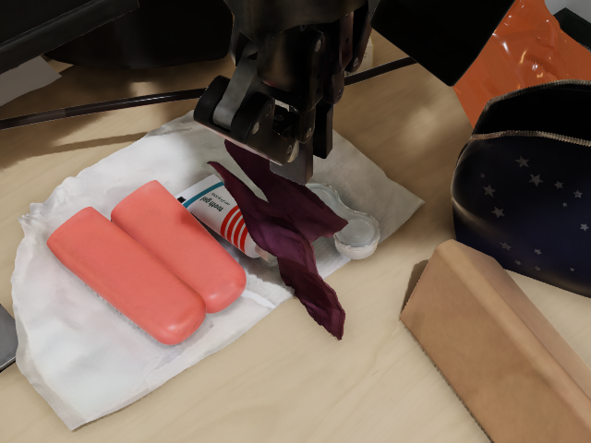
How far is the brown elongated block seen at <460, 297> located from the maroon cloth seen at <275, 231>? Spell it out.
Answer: eleven centimetres
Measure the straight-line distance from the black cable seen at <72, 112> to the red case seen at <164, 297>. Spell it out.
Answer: thirteen centimetres
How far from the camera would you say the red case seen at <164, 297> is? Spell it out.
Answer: sixty centimetres
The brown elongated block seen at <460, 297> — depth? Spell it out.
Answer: fifty-six centimetres
